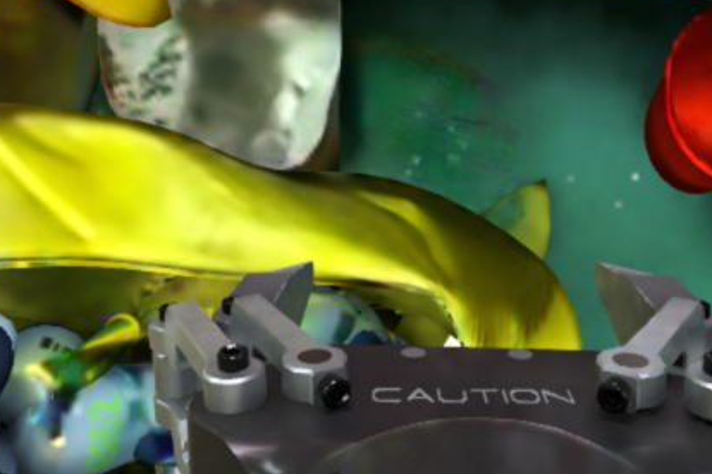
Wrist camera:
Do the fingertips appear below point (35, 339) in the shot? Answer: no
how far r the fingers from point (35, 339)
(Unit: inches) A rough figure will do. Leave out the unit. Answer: 17
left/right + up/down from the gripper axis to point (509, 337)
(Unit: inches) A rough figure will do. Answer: right by 2, down by 6
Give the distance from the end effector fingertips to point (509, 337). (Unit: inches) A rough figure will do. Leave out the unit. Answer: 13
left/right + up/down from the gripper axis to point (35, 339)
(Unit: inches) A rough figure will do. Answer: left by 12, down by 6
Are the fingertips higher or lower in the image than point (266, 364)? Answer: higher
